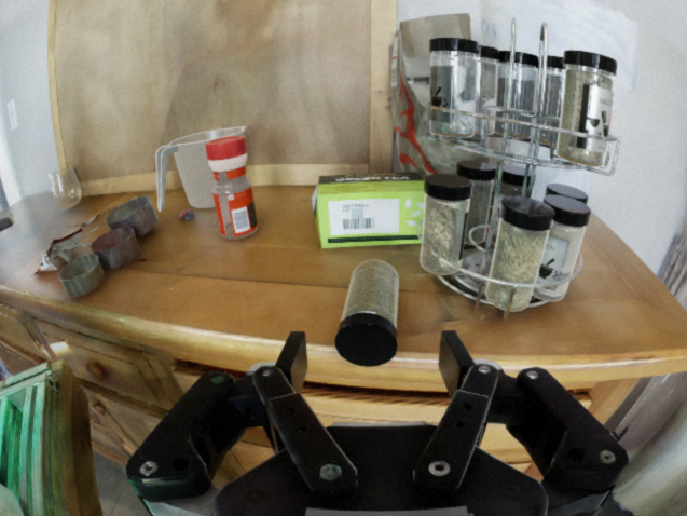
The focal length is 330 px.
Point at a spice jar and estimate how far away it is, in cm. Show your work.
Pixel: (441, 230)
Edge pixels: (424, 215), (466, 222)
Size in pixels = sqrt((466 - 424)^2 + (222 - 215)^2) = 43 px
Actual size: about 4.0 cm
Depth = focal length * actual size / size in pixels = 330 * 4.0 / 43 = 30.7 cm
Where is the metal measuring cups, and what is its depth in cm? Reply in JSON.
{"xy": [140, 212], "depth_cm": 40.7}
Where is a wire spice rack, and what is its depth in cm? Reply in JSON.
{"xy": [477, 263], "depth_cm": 35.2}
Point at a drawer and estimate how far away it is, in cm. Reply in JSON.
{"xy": [114, 363], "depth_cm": 40.4}
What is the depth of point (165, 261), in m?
0.371
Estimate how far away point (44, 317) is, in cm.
40.0
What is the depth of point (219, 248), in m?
0.397
